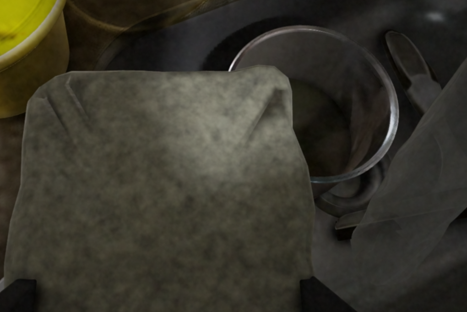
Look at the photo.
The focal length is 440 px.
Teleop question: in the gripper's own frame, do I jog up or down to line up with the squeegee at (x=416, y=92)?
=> Down.
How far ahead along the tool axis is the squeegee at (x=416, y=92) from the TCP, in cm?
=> Approx. 29.9 cm.
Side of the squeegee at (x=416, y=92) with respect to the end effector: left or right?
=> Right.
